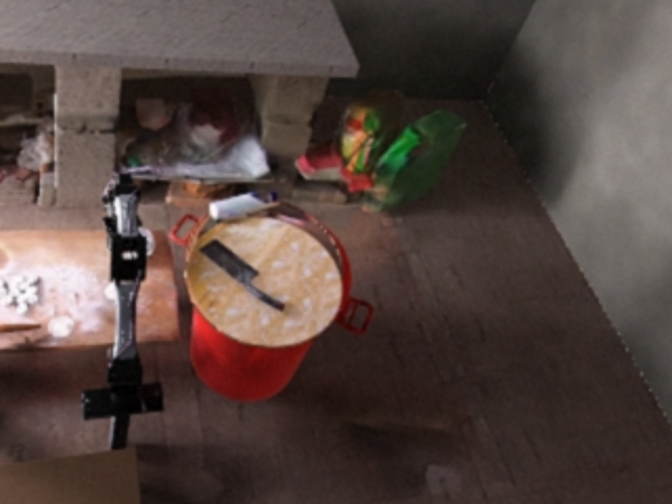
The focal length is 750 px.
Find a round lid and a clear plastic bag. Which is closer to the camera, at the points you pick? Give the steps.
Round lid: pixel (239, 316), depth ≈ 201.3 cm
Clear plastic bag: pixel (185, 124), depth ≈ 275.7 cm
Comparison: 201.3 < 275.7
Closer: round lid
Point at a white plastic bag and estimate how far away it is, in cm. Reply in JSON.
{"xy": [229, 155], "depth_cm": 285.2}
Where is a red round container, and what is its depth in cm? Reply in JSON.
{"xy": [302, 220], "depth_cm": 234.1}
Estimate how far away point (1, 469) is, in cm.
186.4
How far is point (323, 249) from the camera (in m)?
2.25
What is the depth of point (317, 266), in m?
2.20
